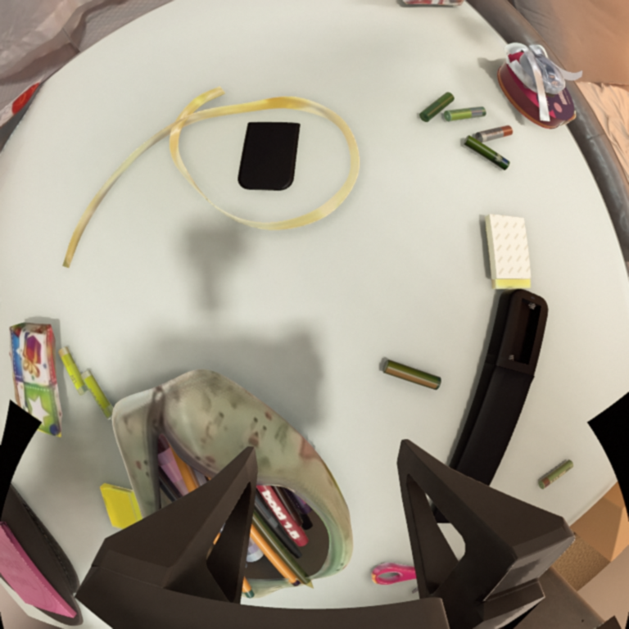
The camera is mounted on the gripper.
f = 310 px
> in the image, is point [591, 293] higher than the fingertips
Yes.
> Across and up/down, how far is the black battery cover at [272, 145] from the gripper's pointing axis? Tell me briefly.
Move the gripper 3.7 cm left and 14.8 cm up.
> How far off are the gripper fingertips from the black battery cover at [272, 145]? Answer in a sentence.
The gap from the gripper tips to the black battery cover is around 21.0 cm.
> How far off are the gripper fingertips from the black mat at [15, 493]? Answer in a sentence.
The gap from the gripper tips to the black mat at [15, 493] is around 41.5 cm.
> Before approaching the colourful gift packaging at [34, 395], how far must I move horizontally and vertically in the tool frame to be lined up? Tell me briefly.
Move 24.6 cm left and 3.2 cm down.
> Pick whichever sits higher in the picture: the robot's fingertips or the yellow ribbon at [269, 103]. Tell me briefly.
In the picture, the yellow ribbon at [269, 103] appears higher than the robot's fingertips.
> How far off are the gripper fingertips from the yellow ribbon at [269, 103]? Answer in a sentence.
The gap from the gripper tips to the yellow ribbon at [269, 103] is around 24.8 cm.
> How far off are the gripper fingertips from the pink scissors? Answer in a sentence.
The gap from the gripper tips to the pink scissors is around 21.6 cm.
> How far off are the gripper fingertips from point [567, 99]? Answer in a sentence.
The gap from the gripper tips to point [567, 99] is around 39.9 cm.
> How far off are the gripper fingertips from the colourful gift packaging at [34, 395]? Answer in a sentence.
The gap from the gripper tips to the colourful gift packaging at [34, 395] is around 25.5 cm.
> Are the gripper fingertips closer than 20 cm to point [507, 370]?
yes
